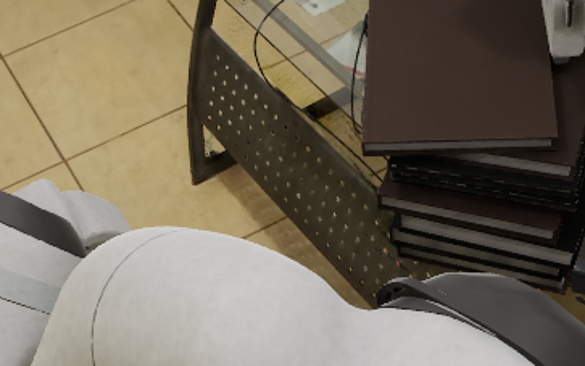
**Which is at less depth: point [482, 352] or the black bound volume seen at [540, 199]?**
point [482, 352]

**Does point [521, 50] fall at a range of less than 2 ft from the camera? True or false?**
false

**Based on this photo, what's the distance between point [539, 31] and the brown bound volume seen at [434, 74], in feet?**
roughly 0.5 ft

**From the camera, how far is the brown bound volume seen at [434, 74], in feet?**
roughly 4.5 ft

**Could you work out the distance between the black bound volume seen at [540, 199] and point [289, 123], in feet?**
roughly 3.2 ft

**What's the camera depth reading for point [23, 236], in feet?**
roughly 2.6 ft

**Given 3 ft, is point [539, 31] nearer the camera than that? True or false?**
false

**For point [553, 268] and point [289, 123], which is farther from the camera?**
point [289, 123]

